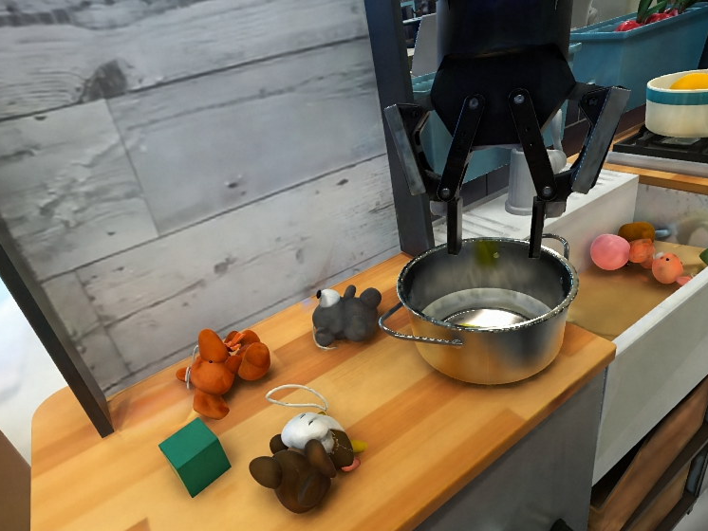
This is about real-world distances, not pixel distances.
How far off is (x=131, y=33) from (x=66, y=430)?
0.309m

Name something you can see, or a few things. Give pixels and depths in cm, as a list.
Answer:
- green block (201, 468): 28.6 cm
- orange rabbit plush (642, 252): 54.3 cm
- grey plush toy (348, 310): 39.2 cm
- silver pot (475, 286): 40.7 cm
- orange plush toy (215, 372): 34.8 cm

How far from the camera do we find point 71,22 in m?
0.301

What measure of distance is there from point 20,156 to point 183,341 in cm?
19.2

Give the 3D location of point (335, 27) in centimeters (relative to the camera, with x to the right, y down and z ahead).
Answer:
(-1.6, -20.9, 39.8)

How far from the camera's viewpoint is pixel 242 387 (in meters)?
0.371

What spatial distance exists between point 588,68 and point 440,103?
0.513 meters

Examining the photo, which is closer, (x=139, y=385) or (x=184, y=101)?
(x=184, y=101)

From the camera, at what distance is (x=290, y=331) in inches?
16.82

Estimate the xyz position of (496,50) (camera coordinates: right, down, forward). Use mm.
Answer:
(77, -116, 244)

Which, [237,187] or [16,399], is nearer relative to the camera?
[237,187]

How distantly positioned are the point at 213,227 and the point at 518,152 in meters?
0.356

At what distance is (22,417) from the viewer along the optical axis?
4.235ft

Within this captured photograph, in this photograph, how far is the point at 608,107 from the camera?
0.807 feet

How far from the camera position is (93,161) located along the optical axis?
0.331 metres

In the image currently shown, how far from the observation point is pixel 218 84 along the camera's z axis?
0.362 m

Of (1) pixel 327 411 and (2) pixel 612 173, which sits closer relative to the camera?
(1) pixel 327 411

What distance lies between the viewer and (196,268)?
39.8cm
